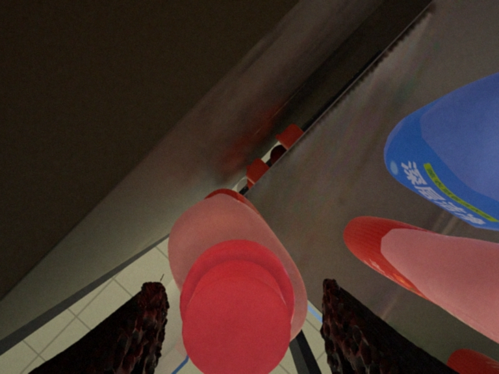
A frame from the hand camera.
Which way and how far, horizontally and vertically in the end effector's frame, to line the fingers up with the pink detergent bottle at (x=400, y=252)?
right 0.101 metres, down 0.042 metres
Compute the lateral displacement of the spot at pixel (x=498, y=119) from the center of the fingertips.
right 0.138 metres
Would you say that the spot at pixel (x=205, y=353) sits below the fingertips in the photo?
yes
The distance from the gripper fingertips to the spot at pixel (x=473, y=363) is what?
0.287 metres
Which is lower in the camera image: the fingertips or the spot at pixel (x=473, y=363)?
the spot at pixel (x=473, y=363)
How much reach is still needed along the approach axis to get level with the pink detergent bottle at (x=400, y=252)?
0.076 metres
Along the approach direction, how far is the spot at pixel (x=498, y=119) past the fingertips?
0.082 metres
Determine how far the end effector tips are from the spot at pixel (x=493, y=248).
0.116 metres
